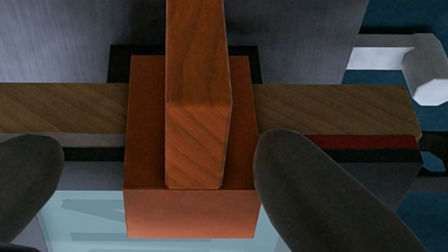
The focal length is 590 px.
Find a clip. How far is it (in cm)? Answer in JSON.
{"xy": [199, 154], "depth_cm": 11.5}
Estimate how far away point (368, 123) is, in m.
0.14
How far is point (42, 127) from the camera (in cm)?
14.3
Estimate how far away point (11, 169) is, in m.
0.10
